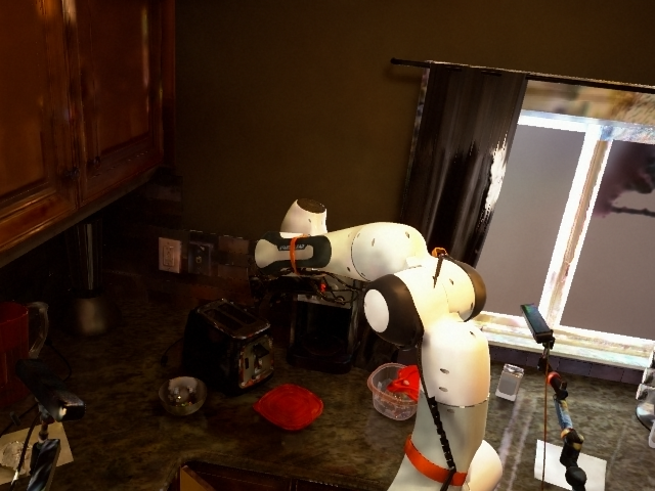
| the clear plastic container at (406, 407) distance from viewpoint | 149cm |
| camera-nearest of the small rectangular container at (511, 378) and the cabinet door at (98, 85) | the cabinet door |
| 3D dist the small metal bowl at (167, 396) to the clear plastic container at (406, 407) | 63cm |
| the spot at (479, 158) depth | 157cm |
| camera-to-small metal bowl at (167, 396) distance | 149cm |
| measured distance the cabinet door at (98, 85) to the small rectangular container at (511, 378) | 134cm |
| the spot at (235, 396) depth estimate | 154cm |
